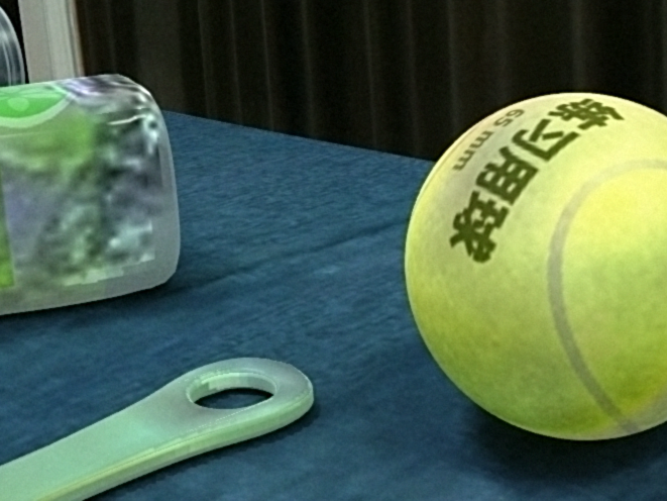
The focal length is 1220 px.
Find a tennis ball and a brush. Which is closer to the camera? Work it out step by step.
Tennis ball: pixel (573, 299), depth ≈ 20.1 cm
Brush: pixel (167, 431), depth ≈ 23.4 cm
Depths: 20.1 < 23.4
Closer: tennis ball
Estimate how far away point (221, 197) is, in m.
0.414
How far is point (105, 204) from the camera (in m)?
0.310
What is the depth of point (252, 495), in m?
0.220
